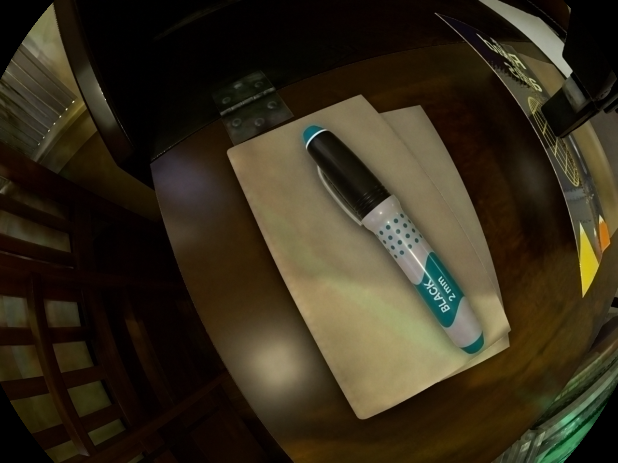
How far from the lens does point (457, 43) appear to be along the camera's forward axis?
15.5 centimetres

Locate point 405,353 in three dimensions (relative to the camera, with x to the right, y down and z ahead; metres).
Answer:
(0.046, 0.058, 0.097)

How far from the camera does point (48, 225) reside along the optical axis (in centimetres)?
34.7

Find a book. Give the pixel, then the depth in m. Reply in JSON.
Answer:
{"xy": [566, 163], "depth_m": 0.075}

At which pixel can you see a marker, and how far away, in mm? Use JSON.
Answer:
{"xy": [427, 280], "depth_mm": 89}

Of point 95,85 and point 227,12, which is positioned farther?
point 227,12

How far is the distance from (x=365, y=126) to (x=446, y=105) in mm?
75

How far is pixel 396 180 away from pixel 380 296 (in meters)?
0.060

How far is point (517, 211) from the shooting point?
118 millimetres

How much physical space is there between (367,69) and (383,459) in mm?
266

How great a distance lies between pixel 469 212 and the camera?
0.380 feet

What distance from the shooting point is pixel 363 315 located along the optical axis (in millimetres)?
102

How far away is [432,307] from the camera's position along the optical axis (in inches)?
3.59

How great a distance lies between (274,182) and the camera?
0.120 meters

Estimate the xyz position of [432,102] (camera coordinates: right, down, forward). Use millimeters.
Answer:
(89, -92, 136)

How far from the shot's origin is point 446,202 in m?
0.118

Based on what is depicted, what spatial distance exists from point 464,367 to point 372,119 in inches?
6.17

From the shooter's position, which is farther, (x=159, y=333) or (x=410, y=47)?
(x=159, y=333)

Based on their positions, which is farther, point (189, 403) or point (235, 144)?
point (189, 403)
